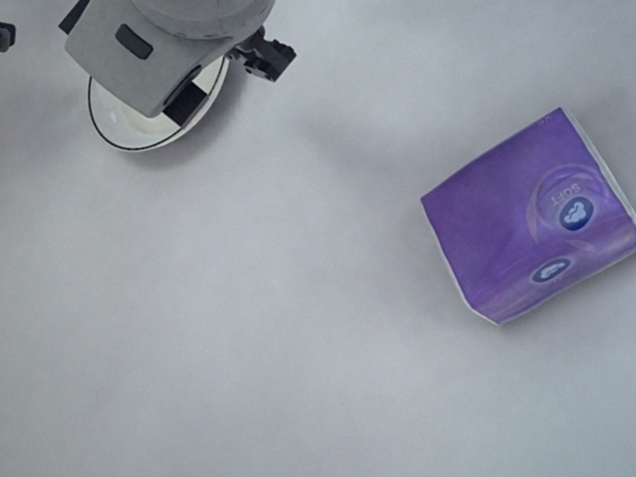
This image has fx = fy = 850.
| object width the purple tissue pack near column 498, row 218 | 0.13 m |
| depth reading for the purple tissue pack near column 498, row 218 | 0.58 m |
